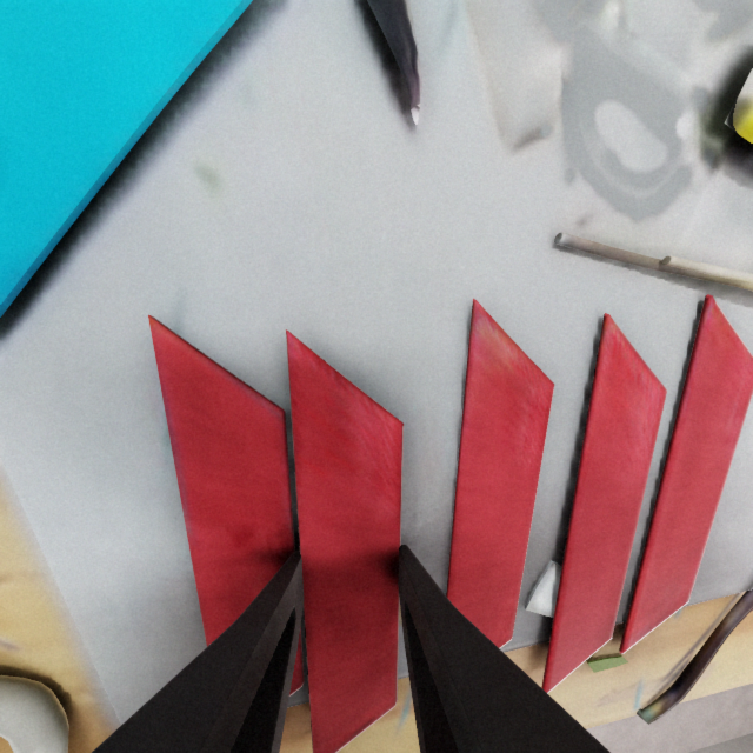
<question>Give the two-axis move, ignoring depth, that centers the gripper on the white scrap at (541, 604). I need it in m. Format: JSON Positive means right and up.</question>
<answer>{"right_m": 0.081, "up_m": -0.038}</answer>
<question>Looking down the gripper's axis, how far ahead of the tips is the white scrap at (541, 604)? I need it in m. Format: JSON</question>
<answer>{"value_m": 0.011}</answer>
